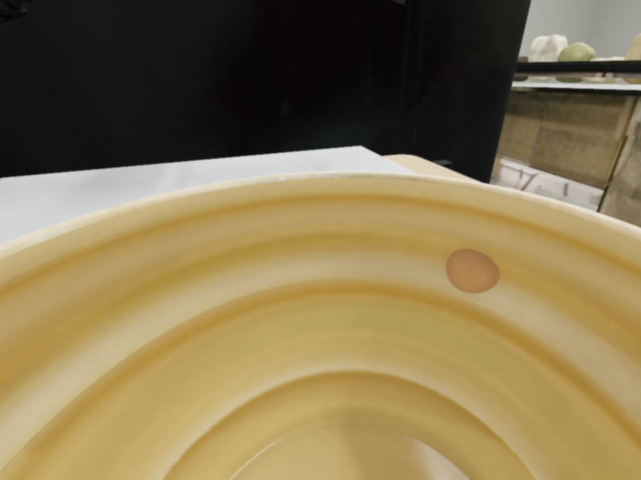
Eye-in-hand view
Depth of point [95, 469] from the viewer? (Unit: centimeters)

6.8 centimetres.

Point [236, 22] from point [488, 41], distance? (Unit: centimeters)

95.6 centimetres.

Is point [221, 265] or is point [488, 41] the farther one from the camera?

Point [488, 41].

If I'm looking through this camera, how far away is point [169, 24]? (Unit: centimeters)

112.4 centimetres.

